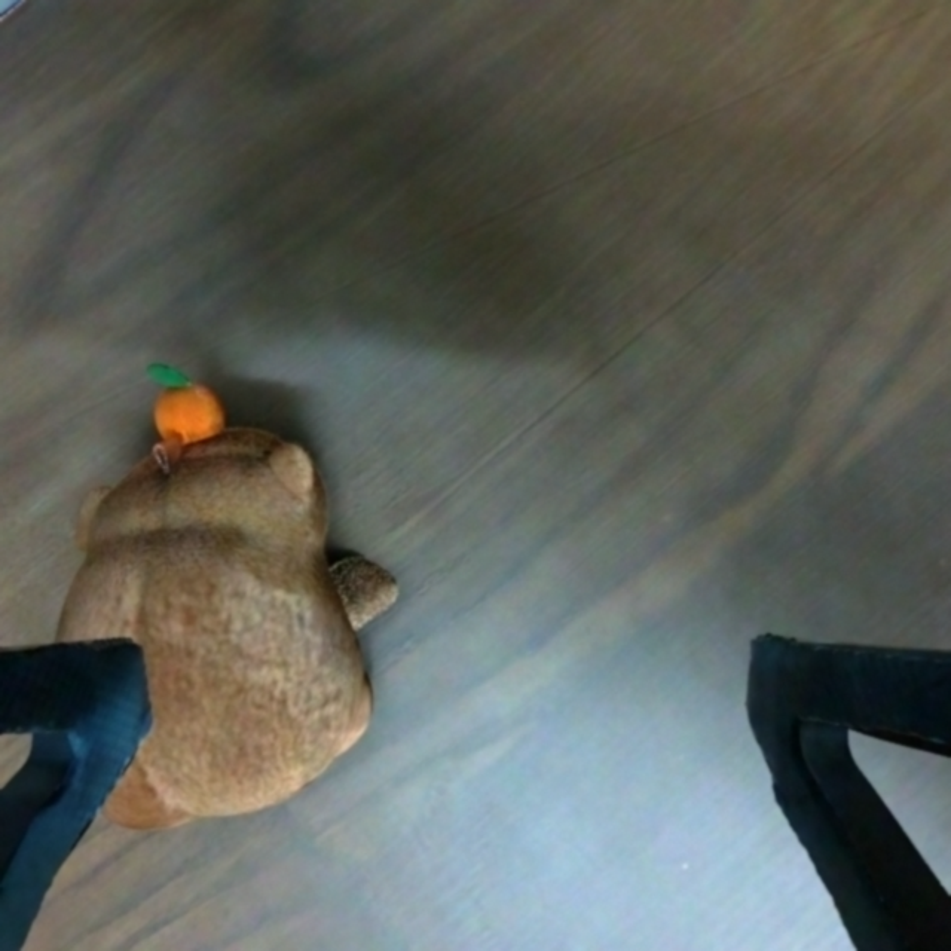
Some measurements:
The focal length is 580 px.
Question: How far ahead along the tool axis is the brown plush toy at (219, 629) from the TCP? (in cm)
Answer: 5.2 centimeters

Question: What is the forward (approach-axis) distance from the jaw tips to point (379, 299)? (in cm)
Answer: 14.7 centimeters

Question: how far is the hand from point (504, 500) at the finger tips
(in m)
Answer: 0.131 meters

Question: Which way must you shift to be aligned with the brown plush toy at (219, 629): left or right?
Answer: left

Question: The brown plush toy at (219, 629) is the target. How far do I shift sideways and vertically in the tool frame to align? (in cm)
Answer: 5.8 centimeters left, 1.4 centimeters down

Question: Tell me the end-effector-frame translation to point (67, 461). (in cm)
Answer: 15.1 centimeters left, 1.6 centimeters up, 13.8 centimeters forward

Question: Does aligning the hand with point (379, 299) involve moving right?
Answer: no

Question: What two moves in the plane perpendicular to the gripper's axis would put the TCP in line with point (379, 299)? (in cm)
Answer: 3.3 centimeters left, 7.7 centimeters up

